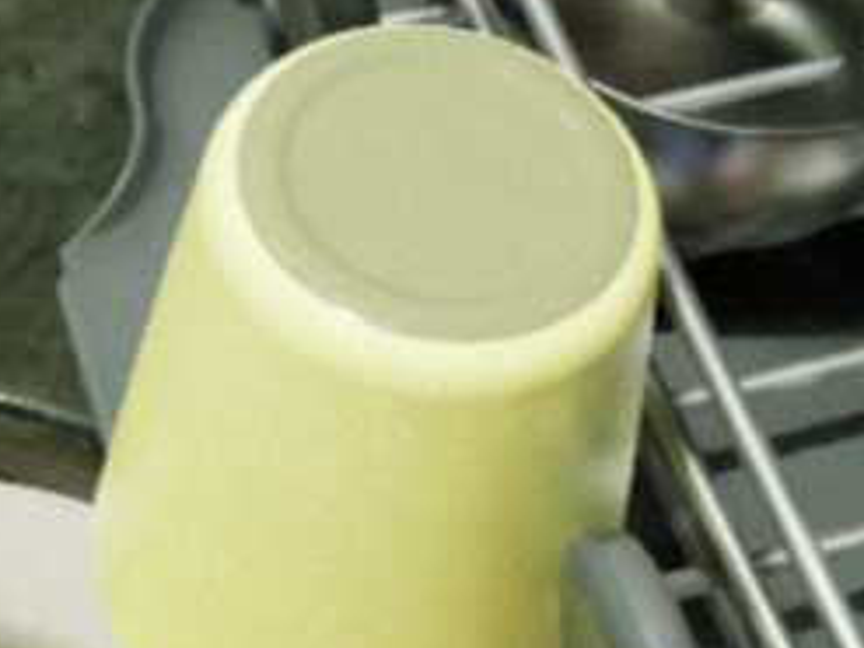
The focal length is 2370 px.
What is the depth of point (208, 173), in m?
0.284
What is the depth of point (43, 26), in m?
0.493
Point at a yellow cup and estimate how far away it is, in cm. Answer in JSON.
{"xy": [299, 513], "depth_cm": 28.7}
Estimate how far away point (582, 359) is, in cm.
27.6
